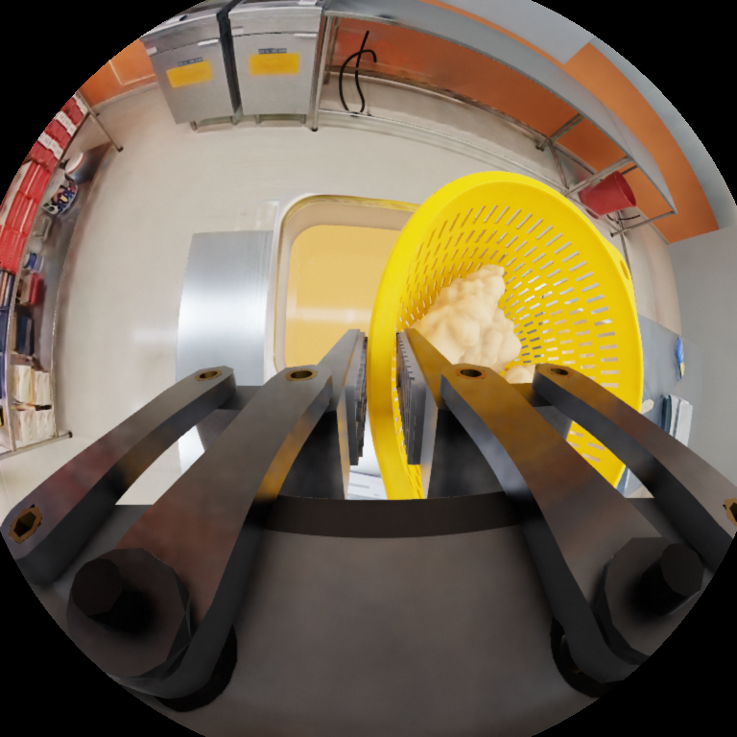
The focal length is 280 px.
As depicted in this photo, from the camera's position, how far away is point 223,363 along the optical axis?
393mm

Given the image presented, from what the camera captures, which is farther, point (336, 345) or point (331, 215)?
point (331, 215)

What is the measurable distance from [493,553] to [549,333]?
0.252 metres

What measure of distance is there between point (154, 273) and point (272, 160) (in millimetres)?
894

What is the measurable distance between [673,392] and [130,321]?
108.55 inches

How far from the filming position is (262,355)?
1.332 feet

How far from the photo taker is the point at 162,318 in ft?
3.600

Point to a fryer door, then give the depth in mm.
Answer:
[268,71], 718 mm

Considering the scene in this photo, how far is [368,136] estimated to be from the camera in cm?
131.6

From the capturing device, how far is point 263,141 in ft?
3.876

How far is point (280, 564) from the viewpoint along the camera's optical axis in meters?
0.019

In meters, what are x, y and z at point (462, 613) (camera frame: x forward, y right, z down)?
(0.014, 0.007, 0.018)

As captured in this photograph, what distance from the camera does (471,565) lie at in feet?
0.059

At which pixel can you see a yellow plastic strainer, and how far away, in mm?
(397, 474), 89 mm

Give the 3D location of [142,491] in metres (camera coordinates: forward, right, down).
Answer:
(1.052, -1.231, 0.672)

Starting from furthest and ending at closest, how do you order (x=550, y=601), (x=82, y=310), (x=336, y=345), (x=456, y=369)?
(x=82, y=310) > (x=336, y=345) > (x=456, y=369) > (x=550, y=601)

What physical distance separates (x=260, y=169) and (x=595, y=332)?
5.499 ft

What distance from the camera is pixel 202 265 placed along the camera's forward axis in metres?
0.382

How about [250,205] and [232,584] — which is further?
[250,205]
